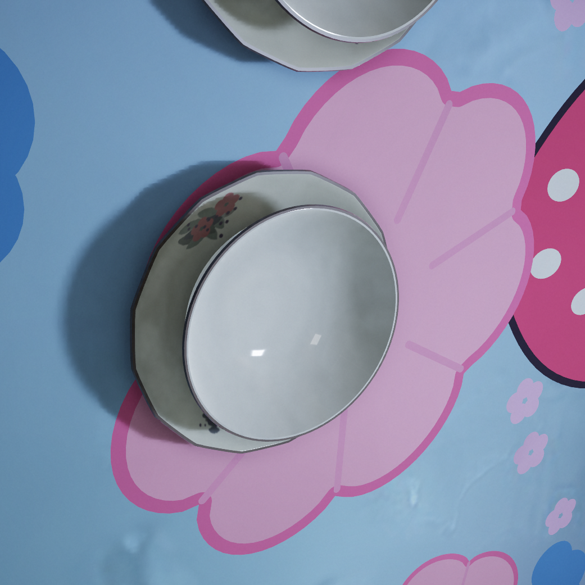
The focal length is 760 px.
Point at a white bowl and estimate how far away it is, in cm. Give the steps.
Pixel: (286, 310)
Endpoints: (201, 410), (377, 234)
Size in the image = √((377 - 201)² + (410 - 234)²) = 249 px
Physical size ≈ 9.0 cm
Distance = focal length · physical size / size in the image = 760 · 9.0 / 249 = 27.5 cm
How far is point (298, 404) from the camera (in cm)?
30.3
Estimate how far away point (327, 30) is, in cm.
23.6
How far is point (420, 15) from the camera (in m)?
0.252
